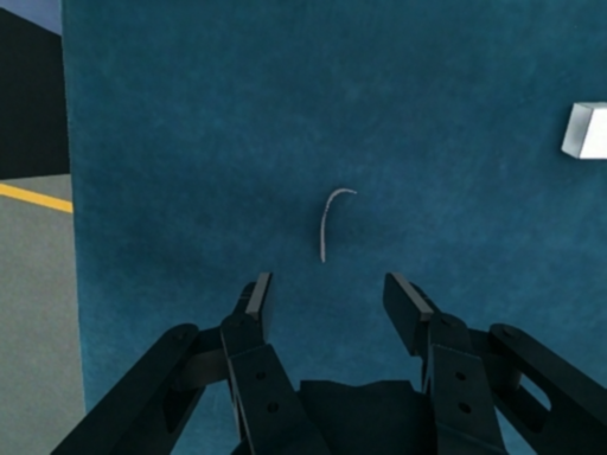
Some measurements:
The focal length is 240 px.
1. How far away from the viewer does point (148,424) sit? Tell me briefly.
I'd estimate 60 millimetres.
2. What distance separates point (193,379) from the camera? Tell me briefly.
Maybe 82 millimetres.
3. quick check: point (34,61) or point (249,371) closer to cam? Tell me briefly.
It looks like point (249,371) is nearer.
